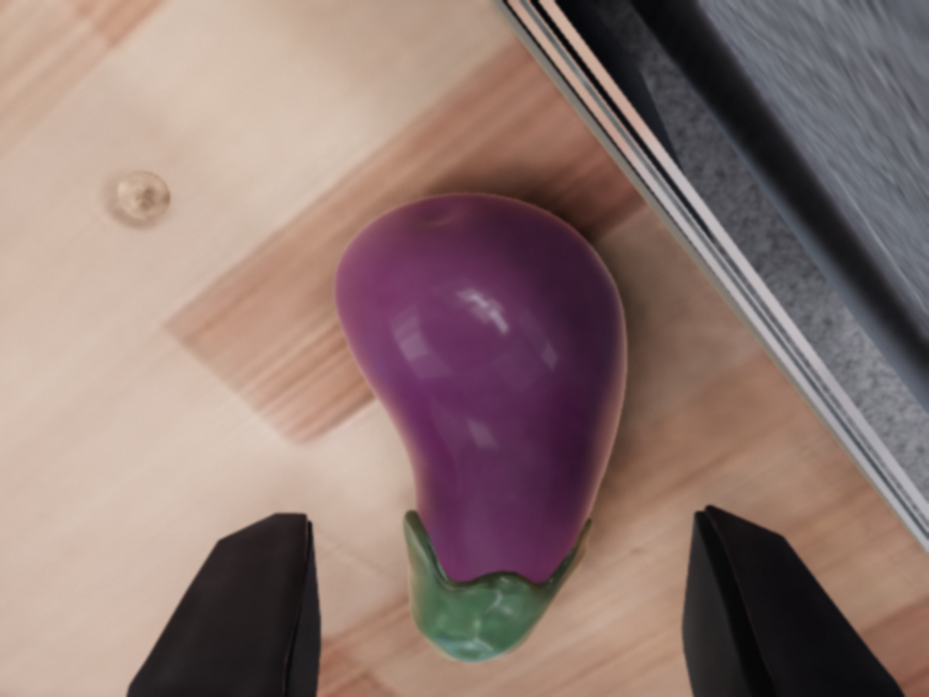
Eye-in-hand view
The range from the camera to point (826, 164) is 14 centimeters.
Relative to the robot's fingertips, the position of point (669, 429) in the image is higher.
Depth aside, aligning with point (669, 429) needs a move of 3 centimeters to the right and 1 centimeter up.
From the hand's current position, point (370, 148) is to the left.
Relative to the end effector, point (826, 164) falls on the right.
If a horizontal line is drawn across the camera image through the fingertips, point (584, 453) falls above it.
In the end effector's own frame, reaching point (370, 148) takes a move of 2 centimeters to the left, 5 centimeters up and 3 centimeters forward.
